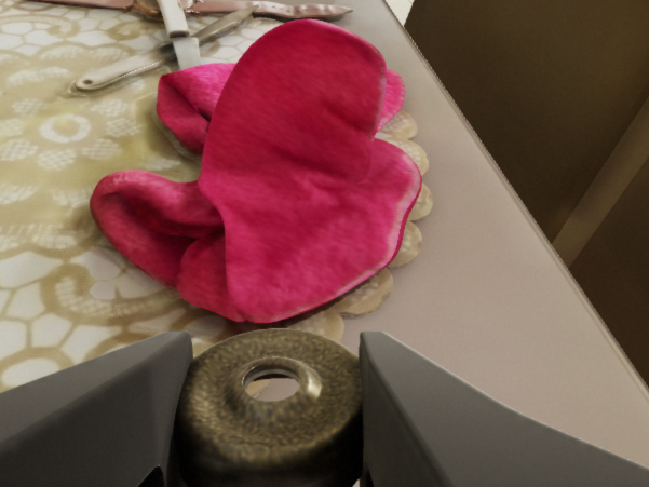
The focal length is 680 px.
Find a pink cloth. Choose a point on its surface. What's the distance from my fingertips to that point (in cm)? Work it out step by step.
Where the fingertips would meet: pixel (277, 385), depth ~ 7.5 cm
Pink cloth: pixel (324, 173), depth ~ 28.1 cm
Forward = object depth - fingertip depth = 28.1 - 7.5 = 20.6 cm
Right of the fingertips ~ 0.4 cm
Down from the fingertips ~ -2.4 cm
Distance = sqrt(forward**2 + right**2 + down**2) = sqrt(20.6**2 + 0.4**2 + (-2.4)**2) = 20.7 cm
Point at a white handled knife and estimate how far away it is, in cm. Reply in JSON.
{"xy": [173, 25], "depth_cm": 42.2}
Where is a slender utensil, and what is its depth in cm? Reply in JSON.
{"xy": [109, 70], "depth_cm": 38.5}
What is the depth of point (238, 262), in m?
0.243
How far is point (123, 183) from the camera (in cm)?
28.4
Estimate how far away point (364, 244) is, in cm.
27.5
